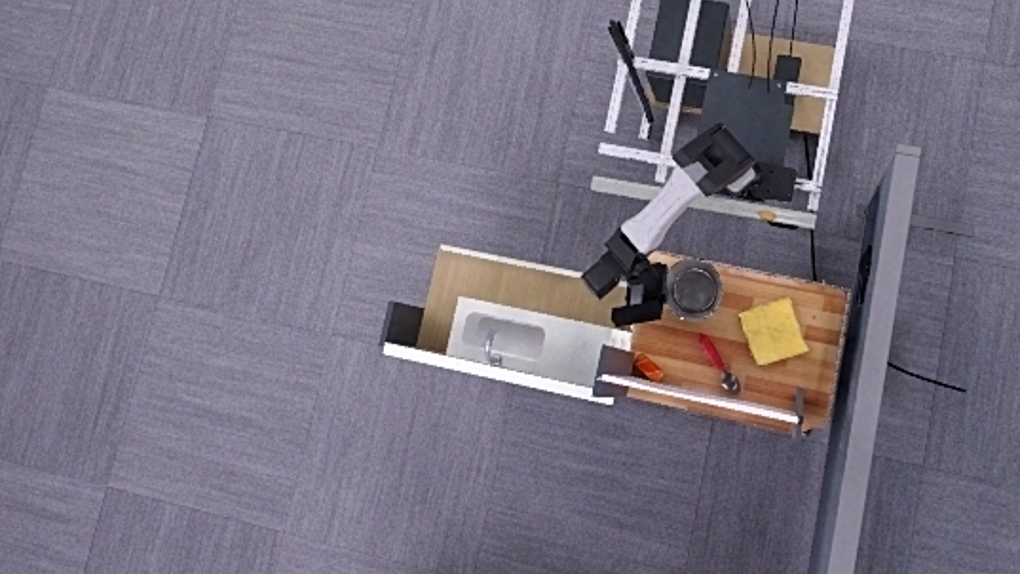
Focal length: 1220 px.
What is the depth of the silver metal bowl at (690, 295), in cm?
236.3
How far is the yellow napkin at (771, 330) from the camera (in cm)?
237.3
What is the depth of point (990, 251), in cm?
294.8
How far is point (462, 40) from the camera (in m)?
3.284
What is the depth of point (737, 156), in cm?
206.2
